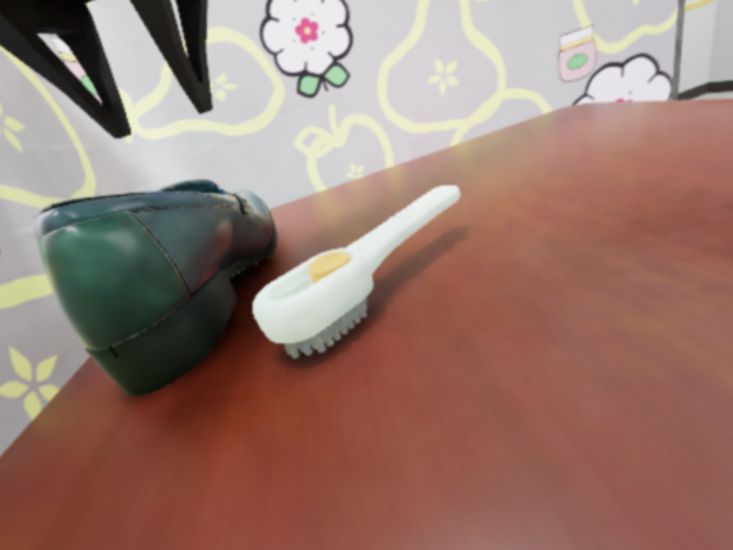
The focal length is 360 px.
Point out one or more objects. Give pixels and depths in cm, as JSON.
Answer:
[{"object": "dark green leather loafer", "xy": [120, 307], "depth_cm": 18.3}]

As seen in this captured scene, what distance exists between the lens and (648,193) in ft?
0.76

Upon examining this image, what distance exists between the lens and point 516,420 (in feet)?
0.40

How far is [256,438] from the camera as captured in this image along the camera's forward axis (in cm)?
14.9

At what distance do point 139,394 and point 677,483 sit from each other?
236 mm

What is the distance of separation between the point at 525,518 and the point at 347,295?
0.12 m

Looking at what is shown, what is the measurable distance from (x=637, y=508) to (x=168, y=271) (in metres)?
0.22

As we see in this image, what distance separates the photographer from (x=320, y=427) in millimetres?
144

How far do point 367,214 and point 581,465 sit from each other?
29.7 cm

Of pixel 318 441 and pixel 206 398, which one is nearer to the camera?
pixel 318 441

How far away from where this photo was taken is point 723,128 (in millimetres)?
286

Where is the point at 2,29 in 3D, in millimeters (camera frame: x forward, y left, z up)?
(169, 177, 120)

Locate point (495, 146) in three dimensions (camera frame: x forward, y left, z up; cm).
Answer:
(45.7, -16.3, 16.4)

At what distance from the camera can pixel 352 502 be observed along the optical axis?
0.11 metres

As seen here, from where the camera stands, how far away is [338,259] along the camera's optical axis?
0.19m

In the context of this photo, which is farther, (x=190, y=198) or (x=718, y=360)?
(x=190, y=198)

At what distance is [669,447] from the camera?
0.10 metres

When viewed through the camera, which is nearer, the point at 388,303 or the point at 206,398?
the point at 206,398
